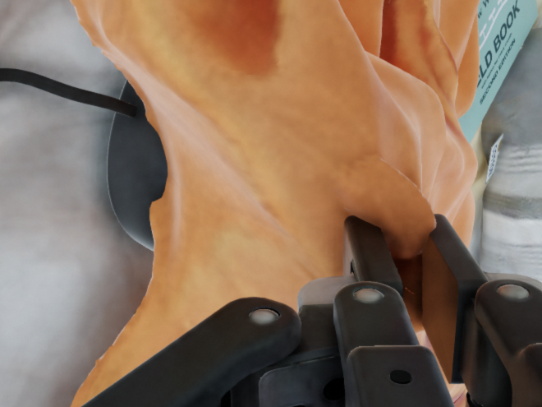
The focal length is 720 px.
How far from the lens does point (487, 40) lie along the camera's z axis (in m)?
0.54

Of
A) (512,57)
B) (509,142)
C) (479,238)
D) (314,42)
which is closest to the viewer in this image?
(314,42)

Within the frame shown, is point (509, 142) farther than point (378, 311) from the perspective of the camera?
Yes

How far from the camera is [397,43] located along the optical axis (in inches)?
12.01

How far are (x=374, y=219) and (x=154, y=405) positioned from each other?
0.07 metres

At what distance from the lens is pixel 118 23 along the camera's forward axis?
0.525 ft

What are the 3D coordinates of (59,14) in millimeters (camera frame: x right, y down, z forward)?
(-72, -64, 242)

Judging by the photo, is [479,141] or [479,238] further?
[479,238]

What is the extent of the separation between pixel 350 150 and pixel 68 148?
5.52 inches

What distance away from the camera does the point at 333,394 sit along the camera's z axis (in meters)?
0.12

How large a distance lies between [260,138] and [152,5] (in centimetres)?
3.6

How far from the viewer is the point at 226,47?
151mm

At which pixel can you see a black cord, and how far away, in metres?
[52, 84], 0.234 metres

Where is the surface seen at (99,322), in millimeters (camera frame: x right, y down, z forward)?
(-67, 47, 281)

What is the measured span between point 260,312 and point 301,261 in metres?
0.07

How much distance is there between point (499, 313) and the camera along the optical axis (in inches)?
4.60

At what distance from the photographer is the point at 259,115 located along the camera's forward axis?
14.9 cm

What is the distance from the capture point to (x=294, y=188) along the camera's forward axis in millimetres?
161
